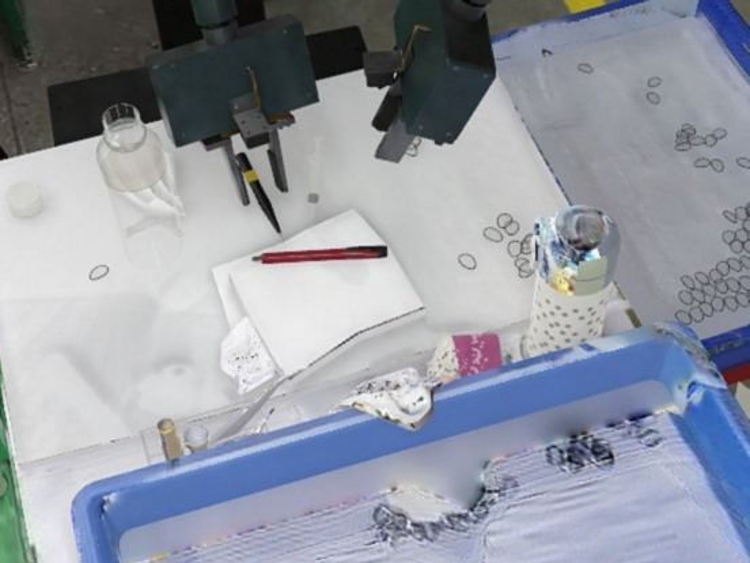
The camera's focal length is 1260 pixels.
To grasp the white scrap, the gripper must open about 4.5 centimetres.
To grasp the clear plastic bottle at [151, 193], the gripper must open about 6.2 centimetres.
